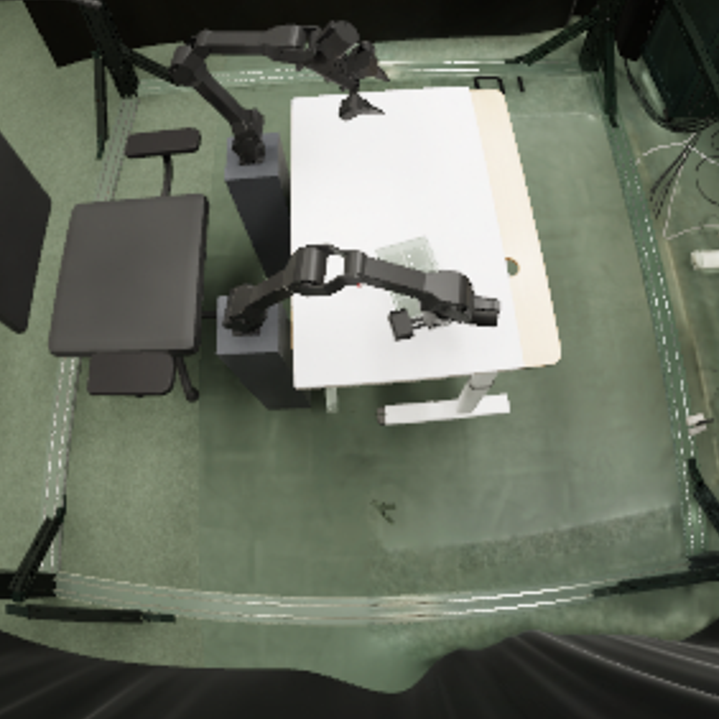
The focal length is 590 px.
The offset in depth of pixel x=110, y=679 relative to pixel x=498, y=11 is -2.5 feet.
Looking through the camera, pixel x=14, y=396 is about 6.3 feet away.
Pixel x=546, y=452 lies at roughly 5.9 feet from the camera.
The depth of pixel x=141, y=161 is 7.3 feet.
